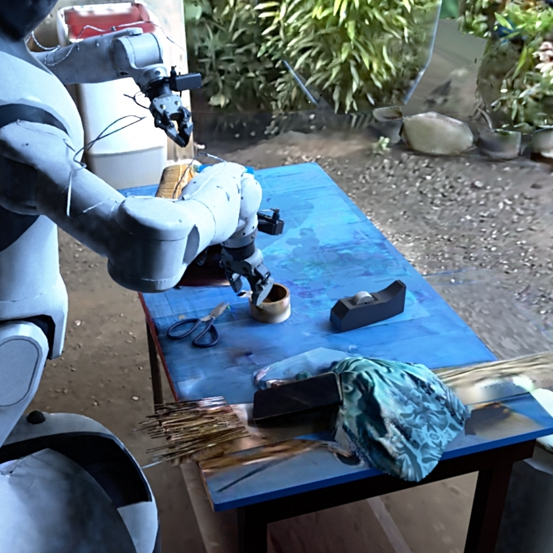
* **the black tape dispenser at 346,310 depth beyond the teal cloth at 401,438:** 30 centimetres.
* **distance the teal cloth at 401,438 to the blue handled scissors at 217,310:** 53 centimetres.
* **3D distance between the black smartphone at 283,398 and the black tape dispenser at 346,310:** 29 centimetres.
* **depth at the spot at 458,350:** 153 centimetres.
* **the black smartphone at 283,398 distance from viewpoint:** 136 centimetres.
